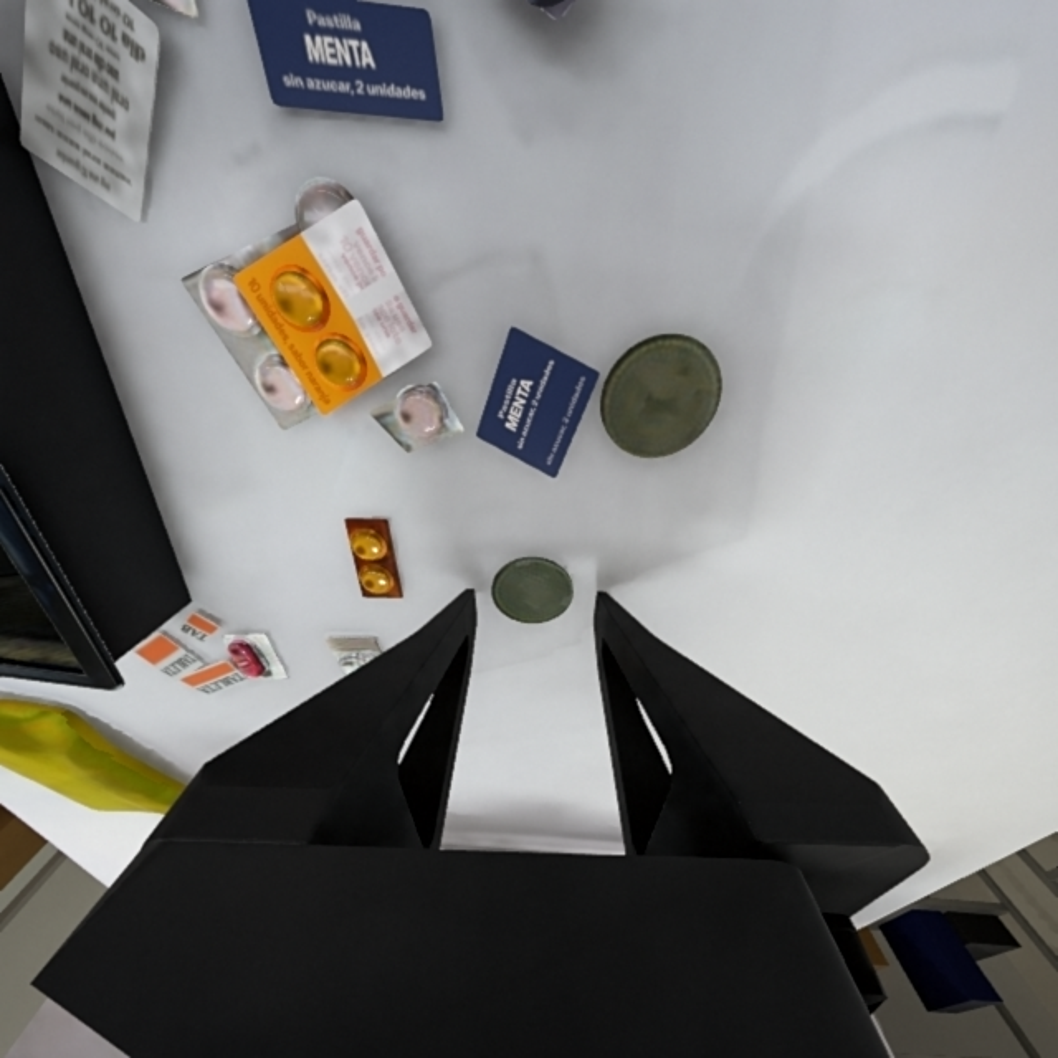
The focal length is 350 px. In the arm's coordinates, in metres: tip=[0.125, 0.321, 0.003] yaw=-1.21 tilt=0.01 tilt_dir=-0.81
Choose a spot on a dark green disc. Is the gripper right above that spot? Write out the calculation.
Dark green disc: pixel (518, 595)
Going straight down, the gripper lands at: (535, 593)
Gap right in the picture ≈ -0.006 m
Gap up in the picture ≈ -0.001 m
Picture right, in the arm's axes = (cos(yaw), sin(yaw)) = (cos(-1.21), sin(-1.21)) = (0.353, -0.936)
Picture up, in the arm's axes = (-sin(yaw), cos(yaw)) = (0.936, 0.353)
Move = gap right · picture right + gap up · picture up = -0.006 · (0.353, -0.936) + (-0.001) · (0.936, 0.353) = (-0.003, 0.005) m
New position = tip + move = (0.125, 0.321) + (-0.003, 0.005) = (0.122, 0.326) m
Length of the move = √((-0.003)² + 0.005²) = 0.006 m
Lined up (within 0.02 m)? 0.006 < 0.02, so yes
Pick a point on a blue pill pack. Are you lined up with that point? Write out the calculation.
Blue pill pack: pixel (402, 83)
Going straight down, the gripper lands at: (535, 593)
Gap right in the picture ≈ -0.027 m
Gap up in the picture ≈ 0.119 m
Picture right, in the arm's axes = (cos(yaw), sin(yaw)) = (cos(-1.21), sin(-1.21)) = (0.353, -0.936)
Picture up, in the arm's axes = (-sin(yaw), cos(yaw)) = (0.936, 0.353)
Move = gap right · picture right + gap up · picture up = -0.027 · (0.353, -0.936) + 0.119 · (0.936, 0.353) = (0.102, 0.067) m
New position = tip + move = (0.125, 0.321) + (0.102, 0.067) = (0.227, 0.388) m
Length of the move = √(0.102² + 0.067²) = 0.122 m
Lined up (within 0.02 m)? 0.122 ≥ 0.02, so no
